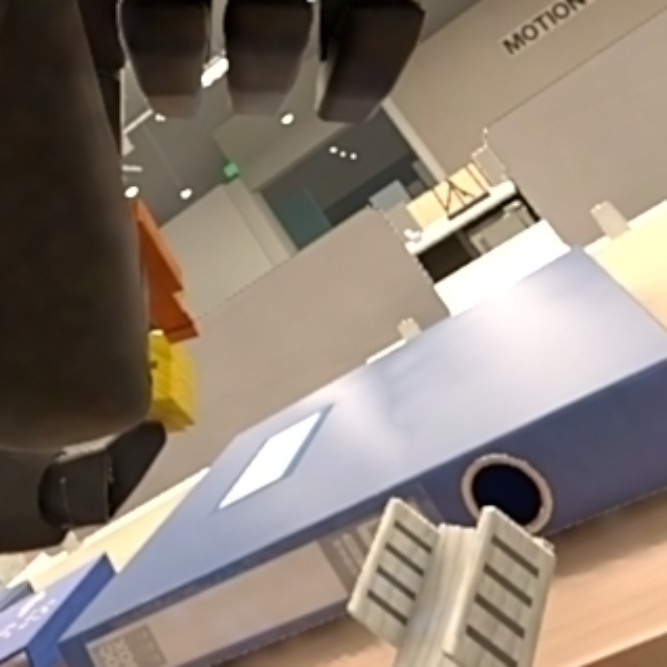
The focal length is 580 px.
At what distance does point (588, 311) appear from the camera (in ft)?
0.976

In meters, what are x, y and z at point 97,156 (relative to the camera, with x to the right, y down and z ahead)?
(-0.026, -0.019, 0.056)

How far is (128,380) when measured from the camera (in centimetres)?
7.4

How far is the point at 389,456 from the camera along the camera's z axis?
0.931ft

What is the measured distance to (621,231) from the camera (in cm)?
116.1

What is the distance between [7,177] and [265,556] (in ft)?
0.841

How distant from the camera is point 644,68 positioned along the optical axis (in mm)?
1085

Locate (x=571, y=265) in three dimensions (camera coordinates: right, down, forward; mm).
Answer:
(142, -51, 388)

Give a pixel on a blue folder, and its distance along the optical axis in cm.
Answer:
[582, 424], 22.8 cm

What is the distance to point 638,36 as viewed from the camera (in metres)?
1.071

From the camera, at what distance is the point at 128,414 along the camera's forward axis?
8.0cm

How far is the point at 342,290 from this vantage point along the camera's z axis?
1.272 metres
